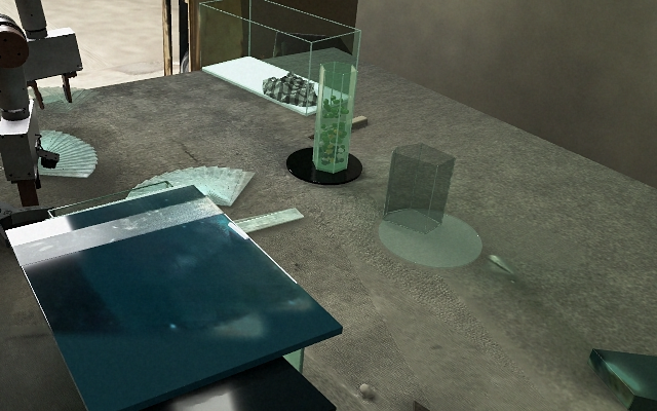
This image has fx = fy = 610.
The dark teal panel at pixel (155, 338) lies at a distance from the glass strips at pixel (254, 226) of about 54.6 centimeters.
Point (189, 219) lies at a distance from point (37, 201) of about 41.8 centimeters.
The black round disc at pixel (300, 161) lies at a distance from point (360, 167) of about 14.0 centimeters.
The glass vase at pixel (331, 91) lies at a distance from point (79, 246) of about 67.8 centimeters.
